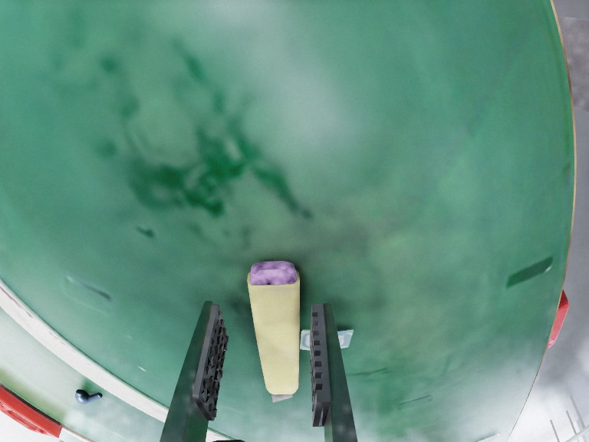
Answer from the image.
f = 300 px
<question>How far does the camera sit from the blue grey earbud at (80,396)? No need to be exact. Don't use digits.</question>
<answer>twenty-two centimetres</answer>
<question>How far does the camera sit from the spot at (202,104)? No need to be exact. Don't use digits.</question>
<answer>eight centimetres</answer>
<question>How far does the camera sit from the yellow utility knife at (277,301)? No need to be exact. Don't use digits.</question>
<answer>eleven centimetres</answer>
<question>How far does the camera sit from the spot at (23,252)? No need to be exact. Don't use digits.</question>
<answer>eleven centimetres</answer>
<question>How far does the camera sit from the spot at (295,334)? No need to be exact. Don't use digits.</question>
<answer>thirteen centimetres</answer>
